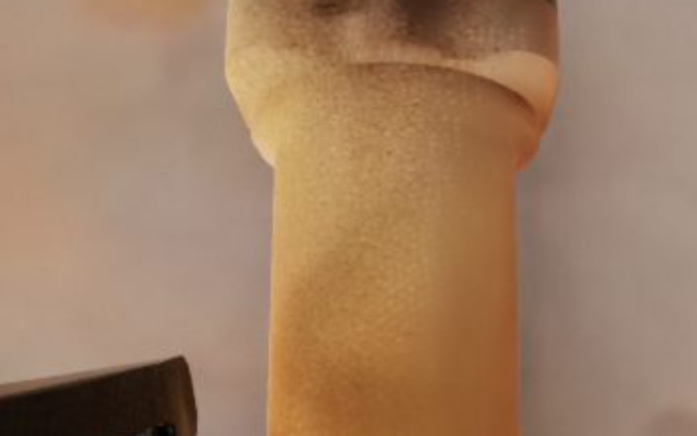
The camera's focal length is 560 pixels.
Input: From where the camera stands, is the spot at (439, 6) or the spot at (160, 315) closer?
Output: spot at (439, 6)
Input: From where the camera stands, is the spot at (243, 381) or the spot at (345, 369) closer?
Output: spot at (345, 369)
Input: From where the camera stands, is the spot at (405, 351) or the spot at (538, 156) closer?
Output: spot at (405, 351)
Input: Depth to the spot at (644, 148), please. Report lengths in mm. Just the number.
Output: 170
